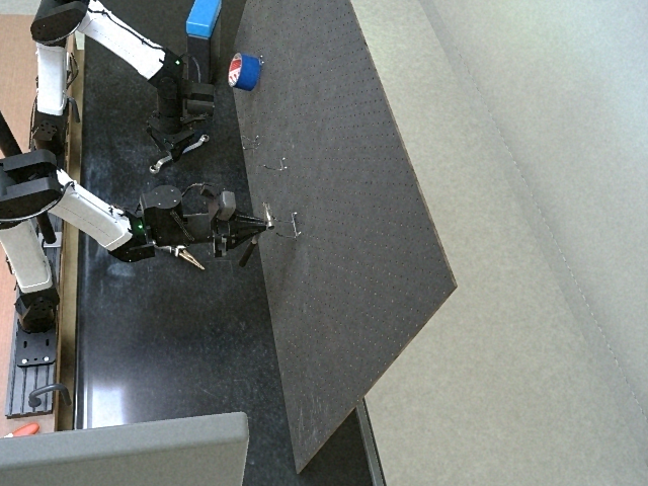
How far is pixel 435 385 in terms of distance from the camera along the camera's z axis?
222.8 cm

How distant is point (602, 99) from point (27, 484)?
2186 millimetres

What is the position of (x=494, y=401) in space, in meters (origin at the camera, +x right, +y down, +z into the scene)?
(0.575, 0.534, 2.223)

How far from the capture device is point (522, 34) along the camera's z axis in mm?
2724

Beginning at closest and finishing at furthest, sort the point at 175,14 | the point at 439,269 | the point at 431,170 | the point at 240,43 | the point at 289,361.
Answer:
the point at 439,269
the point at 289,361
the point at 240,43
the point at 175,14
the point at 431,170

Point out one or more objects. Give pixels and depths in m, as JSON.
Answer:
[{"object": "blue tape roll", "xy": [246, 77], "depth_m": 1.591}]

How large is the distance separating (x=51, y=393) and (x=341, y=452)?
561mm

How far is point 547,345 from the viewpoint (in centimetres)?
239.5

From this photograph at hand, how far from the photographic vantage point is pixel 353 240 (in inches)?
41.60

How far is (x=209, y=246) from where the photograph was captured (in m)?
1.513

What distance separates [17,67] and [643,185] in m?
1.909

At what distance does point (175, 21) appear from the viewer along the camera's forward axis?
2.023 metres

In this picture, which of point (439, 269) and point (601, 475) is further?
point (601, 475)

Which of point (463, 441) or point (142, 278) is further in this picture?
point (463, 441)

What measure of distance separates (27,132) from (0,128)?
1.792ft

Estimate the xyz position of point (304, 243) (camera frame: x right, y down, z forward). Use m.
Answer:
(-0.038, 0.001, 1.262)

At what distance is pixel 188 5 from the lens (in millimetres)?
2085

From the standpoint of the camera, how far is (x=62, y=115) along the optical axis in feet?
4.894
